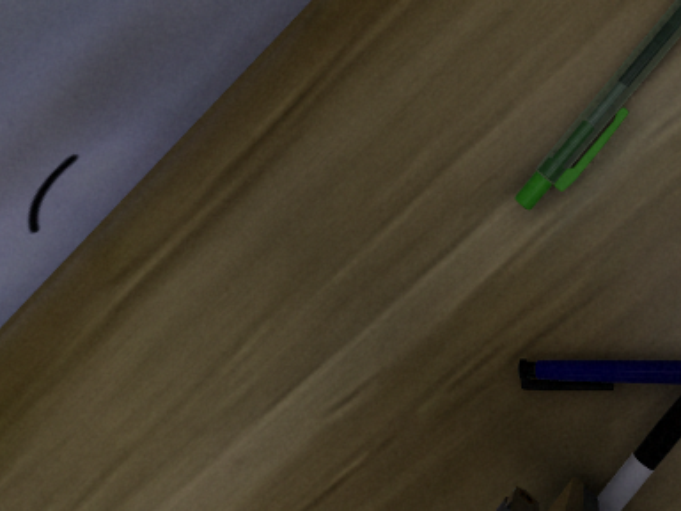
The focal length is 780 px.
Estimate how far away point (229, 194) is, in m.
0.379
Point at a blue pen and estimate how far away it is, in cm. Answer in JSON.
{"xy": [596, 378], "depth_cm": 31.9}
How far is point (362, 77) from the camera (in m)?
0.356
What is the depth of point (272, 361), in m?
0.373
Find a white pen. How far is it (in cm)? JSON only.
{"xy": [630, 476], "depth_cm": 29.4}
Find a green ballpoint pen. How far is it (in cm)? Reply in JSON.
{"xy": [559, 157], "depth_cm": 31.9}
